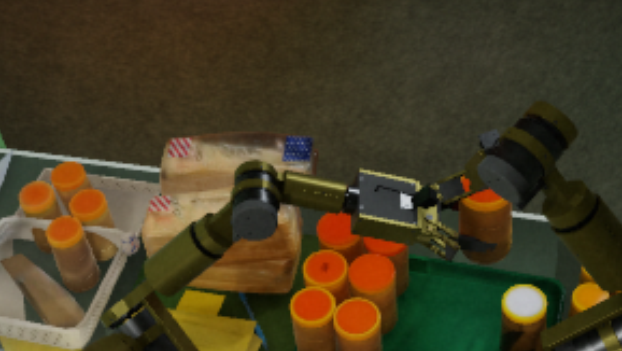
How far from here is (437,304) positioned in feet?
6.849

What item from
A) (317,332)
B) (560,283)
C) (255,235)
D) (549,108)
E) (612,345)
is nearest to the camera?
(549,108)

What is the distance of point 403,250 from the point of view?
2029 mm

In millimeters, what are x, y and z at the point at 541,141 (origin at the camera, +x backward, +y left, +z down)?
(-1339, -253, -38)

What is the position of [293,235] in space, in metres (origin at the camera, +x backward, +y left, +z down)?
(-2.035, 0.029, 0.102)

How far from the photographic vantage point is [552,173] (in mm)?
1359

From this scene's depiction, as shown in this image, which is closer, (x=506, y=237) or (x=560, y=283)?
(x=506, y=237)

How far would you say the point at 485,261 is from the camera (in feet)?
5.799

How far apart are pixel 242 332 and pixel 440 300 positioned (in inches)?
13.66

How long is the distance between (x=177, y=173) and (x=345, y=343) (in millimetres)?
441

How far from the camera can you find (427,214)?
1740 mm

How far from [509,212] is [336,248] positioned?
40.3cm

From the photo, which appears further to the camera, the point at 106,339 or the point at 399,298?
the point at 399,298

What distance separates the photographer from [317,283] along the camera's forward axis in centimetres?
197.3

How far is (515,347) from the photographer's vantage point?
1.955 metres

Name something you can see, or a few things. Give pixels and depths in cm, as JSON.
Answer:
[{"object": "white topped jar", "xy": [528, 343], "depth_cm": 194.1}, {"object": "orange capped jar", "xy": [485, 222], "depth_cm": 170.5}]

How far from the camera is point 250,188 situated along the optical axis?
1649 millimetres

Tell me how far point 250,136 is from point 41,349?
52.9 centimetres
